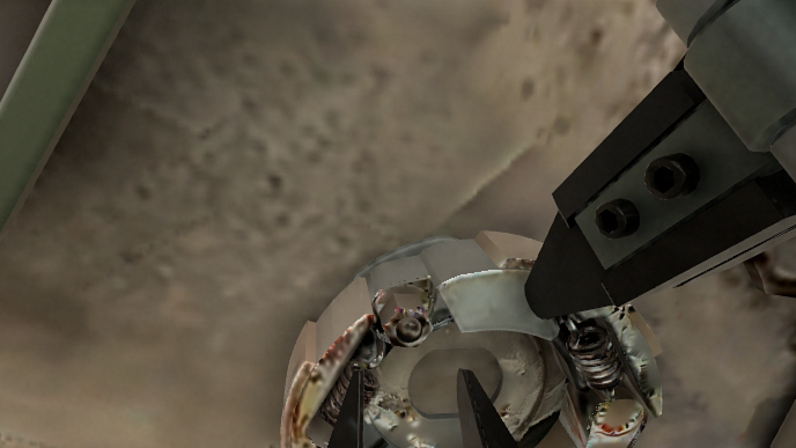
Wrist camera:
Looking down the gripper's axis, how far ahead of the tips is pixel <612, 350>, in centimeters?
2.0
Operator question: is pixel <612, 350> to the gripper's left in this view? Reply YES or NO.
NO
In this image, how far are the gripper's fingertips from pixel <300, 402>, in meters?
0.034
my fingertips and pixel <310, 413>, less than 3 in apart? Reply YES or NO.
YES
